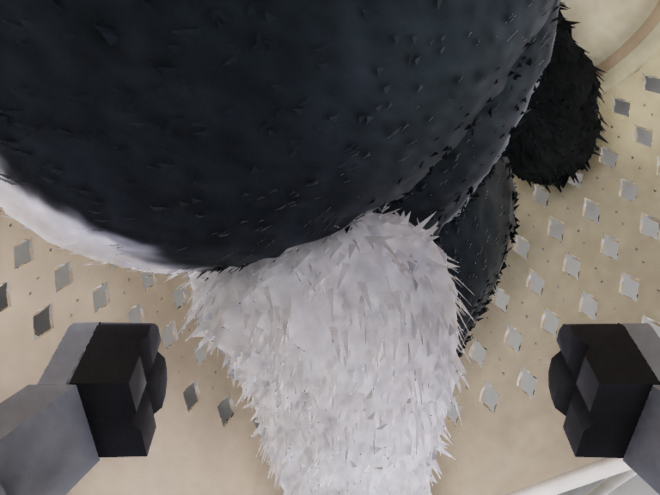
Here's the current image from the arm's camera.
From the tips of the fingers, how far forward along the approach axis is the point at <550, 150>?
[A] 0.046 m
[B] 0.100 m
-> B
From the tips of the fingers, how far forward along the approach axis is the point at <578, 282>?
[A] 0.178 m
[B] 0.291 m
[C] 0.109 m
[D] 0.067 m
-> D
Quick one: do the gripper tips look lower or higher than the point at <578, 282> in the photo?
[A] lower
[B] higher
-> A
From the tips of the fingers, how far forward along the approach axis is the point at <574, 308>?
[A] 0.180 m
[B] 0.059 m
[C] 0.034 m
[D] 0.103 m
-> B
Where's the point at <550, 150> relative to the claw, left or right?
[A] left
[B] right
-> B
